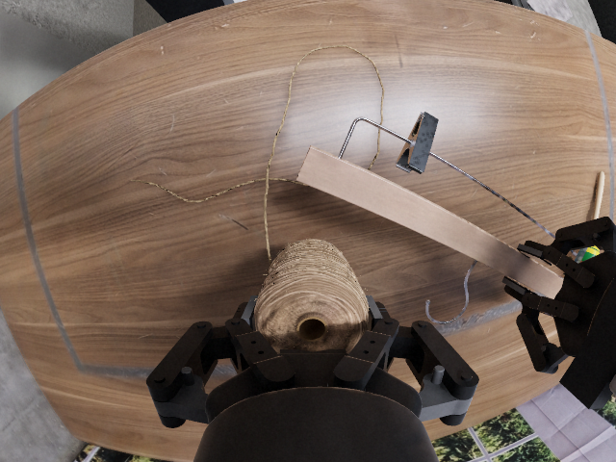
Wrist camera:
Check which of the spot at pixel (477, 286) and the wooden bar seen at (435, 220) is farther from the camera. The spot at pixel (477, 286).
What depth would a depth sensor at the camera report for the spot at pixel (392, 165), in centimetres? A rough figure will do. 31 centimetres.
Depth check: is the spot at pixel (471, 411) in front of the spot at pixel (263, 361) from the camera's point of view? Write 1 for yes and 0 for no. 0
is the spot at pixel (235, 363) further away than 28 centimetres from cam
Write 1 for yes and 0 for no. 0
What is the distance between the camera and the spot at pixel (197, 135), in centimetres? A rough figure will do. 30 centimetres.
What's the distance to the spot at pixel (220, 296) from the camera position, in centimetres? A rough figure will do. 33 centimetres.
How far is the wooden bar seen at (435, 220) to the spot at pixel (392, 165), in centimetres? A rough figure will do. 11 centimetres.
